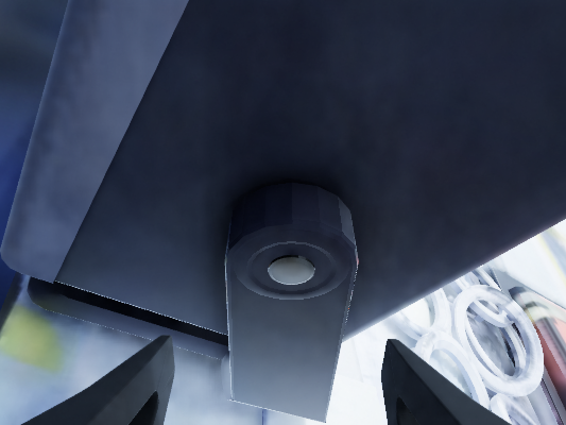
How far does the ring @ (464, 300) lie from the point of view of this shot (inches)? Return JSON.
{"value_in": 12.6}

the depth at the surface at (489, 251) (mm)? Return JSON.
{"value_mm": 110}

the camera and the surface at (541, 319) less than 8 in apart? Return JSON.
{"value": false}

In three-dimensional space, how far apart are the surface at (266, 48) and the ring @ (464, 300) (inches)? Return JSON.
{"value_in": 12.1}

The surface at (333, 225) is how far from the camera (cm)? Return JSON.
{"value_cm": 8.4}

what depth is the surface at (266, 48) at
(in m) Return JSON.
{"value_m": 0.069}

